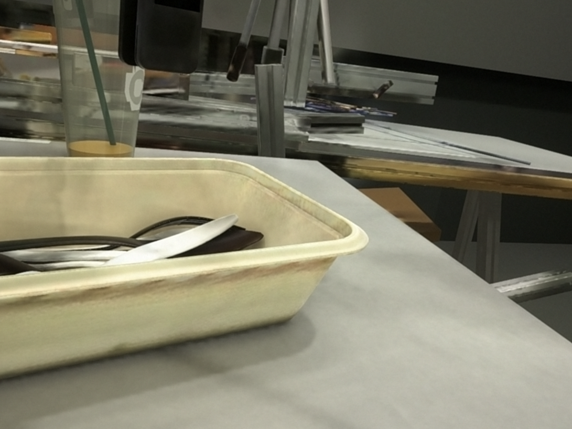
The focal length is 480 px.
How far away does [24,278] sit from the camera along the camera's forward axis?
0.139 metres

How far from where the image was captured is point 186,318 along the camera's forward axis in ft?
0.624

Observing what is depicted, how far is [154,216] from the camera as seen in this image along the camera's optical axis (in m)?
0.293

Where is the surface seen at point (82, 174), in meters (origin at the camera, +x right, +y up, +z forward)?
(-0.116, 0.023, 0.271)

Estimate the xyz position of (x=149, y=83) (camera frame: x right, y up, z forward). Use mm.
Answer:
(-228, 219, 788)

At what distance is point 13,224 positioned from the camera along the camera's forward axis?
0.830ft

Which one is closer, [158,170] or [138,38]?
[138,38]

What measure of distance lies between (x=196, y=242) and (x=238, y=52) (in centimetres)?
65.3

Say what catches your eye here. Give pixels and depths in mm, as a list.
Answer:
- cutlery [164,223]: 260 mm
- white plastic utensil [220,225]: 261 mm

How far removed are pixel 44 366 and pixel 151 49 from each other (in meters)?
0.119

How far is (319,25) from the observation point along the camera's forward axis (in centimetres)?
106.8

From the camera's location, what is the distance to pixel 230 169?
1.035 ft

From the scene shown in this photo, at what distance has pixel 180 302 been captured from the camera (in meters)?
0.182

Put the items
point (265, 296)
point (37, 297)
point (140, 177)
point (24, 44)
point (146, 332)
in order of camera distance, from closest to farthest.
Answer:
point (37, 297) < point (146, 332) < point (265, 296) < point (140, 177) < point (24, 44)

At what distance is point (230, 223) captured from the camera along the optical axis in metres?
0.264

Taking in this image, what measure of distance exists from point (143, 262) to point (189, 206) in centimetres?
14.8

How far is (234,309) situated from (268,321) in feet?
0.080

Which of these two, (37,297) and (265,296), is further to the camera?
(265,296)
